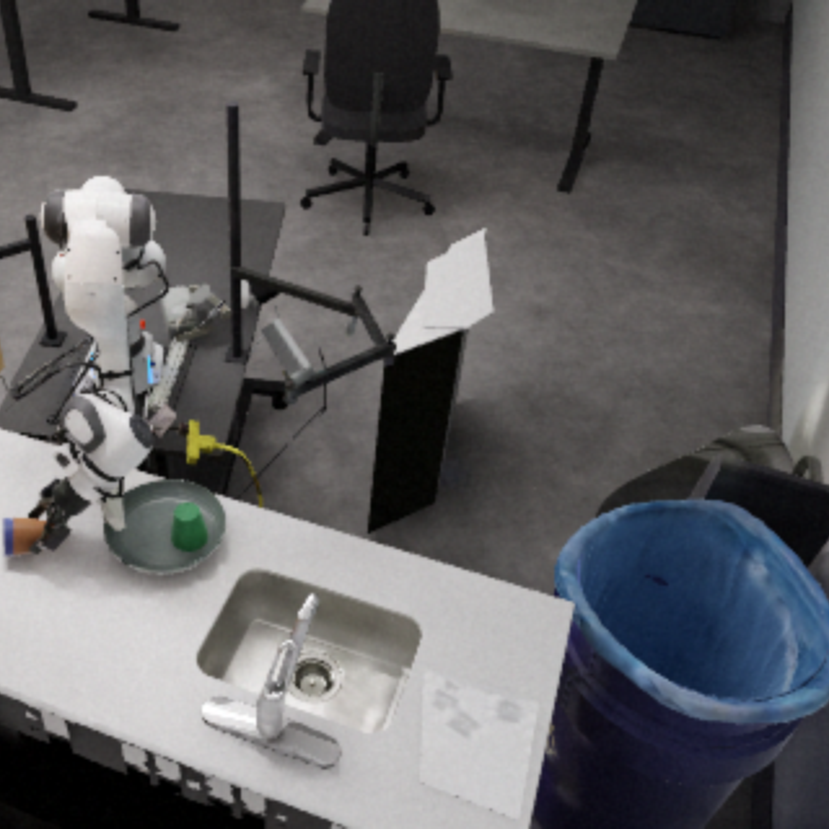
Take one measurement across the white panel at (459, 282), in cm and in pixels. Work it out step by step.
True size: about 19.6 cm
Edges: (424, 282), (489, 282)
Apparent size = 489 - 424 = 65 px
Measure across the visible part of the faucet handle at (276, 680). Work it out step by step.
True size: about 14.1 cm
Edges: (266, 724), (286, 640)
Apparent size = sqrt((286 - 266)^2 + (724 - 640)^2) = 86 px
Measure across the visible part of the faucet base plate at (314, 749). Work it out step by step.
True size: about 25.5 cm
Edges: (202, 705), (339, 756)
Apparent size = sqrt((339 - 202)^2 + (756 - 705)^2) = 146 px
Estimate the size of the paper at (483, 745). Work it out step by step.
True size: about 18.5 cm
Edges: (422, 735), (530, 753)
Apparent size = sqrt((530 - 422)^2 + (753 - 735)^2) = 109 px
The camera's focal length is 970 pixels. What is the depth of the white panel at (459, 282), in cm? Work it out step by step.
Distance = focal length * true size / apparent size = 970 * 19.6 / 65 = 292.5 cm
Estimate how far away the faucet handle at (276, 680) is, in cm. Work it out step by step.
Distance = focal length * true size / apparent size = 970 * 14.1 / 86 = 159.0 cm
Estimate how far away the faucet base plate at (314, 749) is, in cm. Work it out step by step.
Distance = focal length * true size / apparent size = 970 * 25.5 / 146 = 169.4 cm
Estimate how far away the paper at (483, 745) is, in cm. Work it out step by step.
Distance = focal length * true size / apparent size = 970 * 18.5 / 109 = 164.6 cm
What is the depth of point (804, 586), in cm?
200.3
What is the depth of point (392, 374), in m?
2.73
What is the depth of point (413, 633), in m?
1.91
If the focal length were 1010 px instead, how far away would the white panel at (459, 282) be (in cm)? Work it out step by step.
Distance = focal length * true size / apparent size = 1010 * 19.6 / 65 = 304.6 cm
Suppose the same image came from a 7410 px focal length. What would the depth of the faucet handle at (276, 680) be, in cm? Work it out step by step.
Distance = focal length * true size / apparent size = 7410 * 14.1 / 86 = 1214.9 cm
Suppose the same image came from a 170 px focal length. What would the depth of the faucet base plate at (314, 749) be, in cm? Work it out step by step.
Distance = focal length * true size / apparent size = 170 * 25.5 / 146 = 29.7 cm
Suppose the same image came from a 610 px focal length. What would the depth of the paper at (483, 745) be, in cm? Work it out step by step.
Distance = focal length * true size / apparent size = 610 * 18.5 / 109 = 103.5 cm
